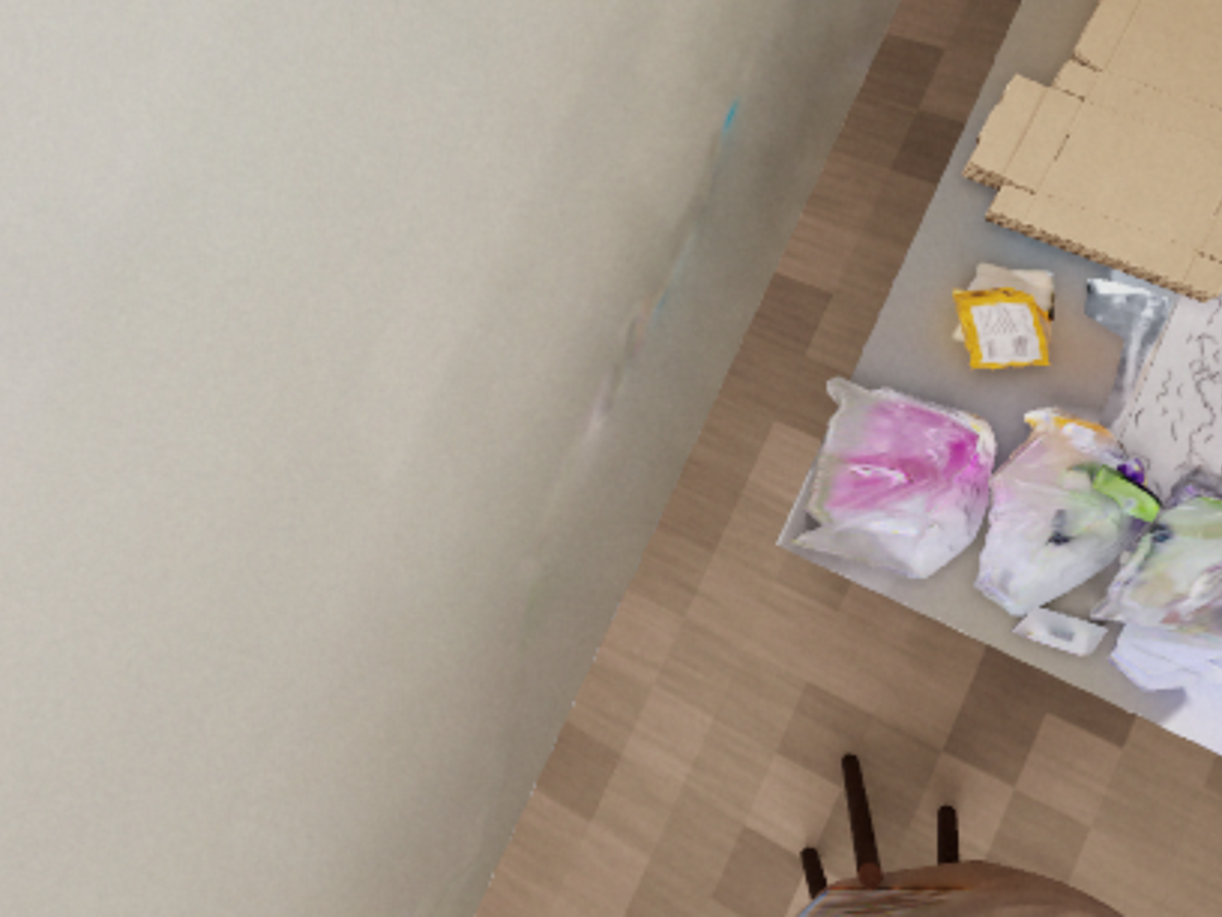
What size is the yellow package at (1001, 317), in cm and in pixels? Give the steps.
Real span ≈ 8.6 cm
Endpoints: (1000, 287), (1005, 365)
Apparent span = √((1005 − 1000)² + (365 − 287)²) = 78 px
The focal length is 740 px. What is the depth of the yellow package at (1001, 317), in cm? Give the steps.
Depth = focal length × real span / apparent span = 740 × 8.6 / 78 = 81.6 cm
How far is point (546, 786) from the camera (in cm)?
158.9
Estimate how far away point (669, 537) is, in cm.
162.6
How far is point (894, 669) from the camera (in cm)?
149.1
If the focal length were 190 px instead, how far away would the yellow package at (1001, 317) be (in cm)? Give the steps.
Depth = focal length × real span / apparent span = 190 × 8.6 / 78 = 20.9 cm
